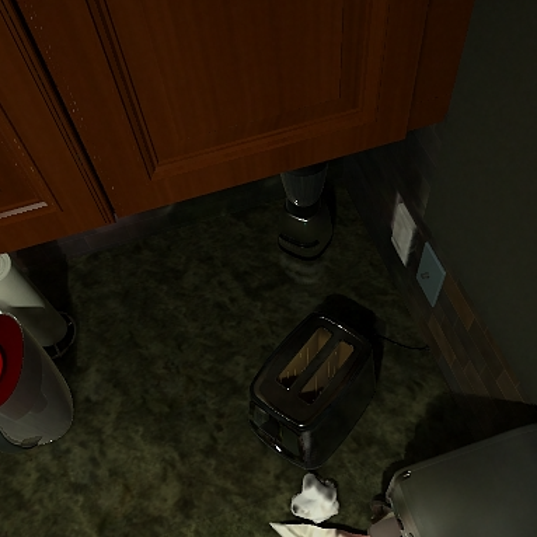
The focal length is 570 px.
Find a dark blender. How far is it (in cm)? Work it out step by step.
Location: (311, 241)
Edges: (277, 227), (332, 227)
Size in pixels = 332 − 277 = 55 px
True size ≈ 12.9 cm
Depth = focal length × true size / size in pixels = 570 × 12.9 / 55 = 133.7 cm
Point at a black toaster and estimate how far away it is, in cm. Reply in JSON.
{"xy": [300, 410], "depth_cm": 97.6}
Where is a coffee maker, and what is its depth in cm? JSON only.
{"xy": [457, 518], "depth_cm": 71.3}
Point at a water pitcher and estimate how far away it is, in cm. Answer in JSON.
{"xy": [11, 400], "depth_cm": 96.3}
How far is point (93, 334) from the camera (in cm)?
129.1
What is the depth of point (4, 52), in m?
0.55
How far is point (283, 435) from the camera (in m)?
1.03
